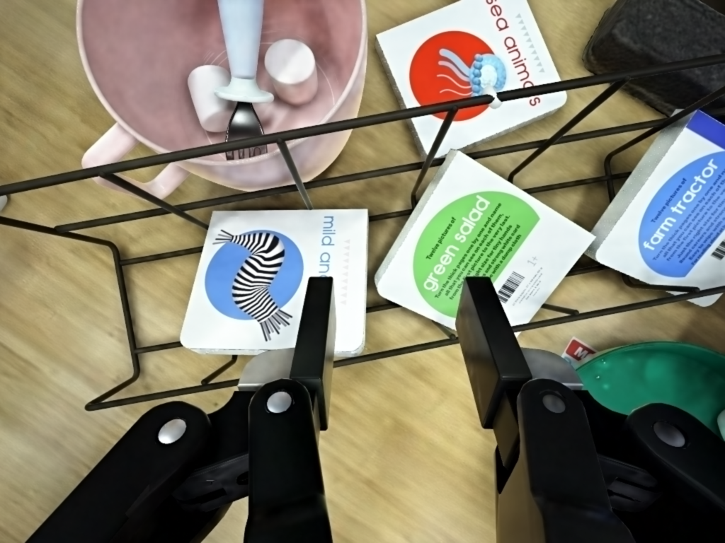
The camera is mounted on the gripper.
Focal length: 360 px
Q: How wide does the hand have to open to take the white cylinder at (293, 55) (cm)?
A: 2.8 cm
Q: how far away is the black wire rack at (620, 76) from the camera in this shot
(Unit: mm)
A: 134 mm
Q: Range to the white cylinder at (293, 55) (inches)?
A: 8.2 in
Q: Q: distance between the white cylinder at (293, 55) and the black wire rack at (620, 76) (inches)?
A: 6.4 in
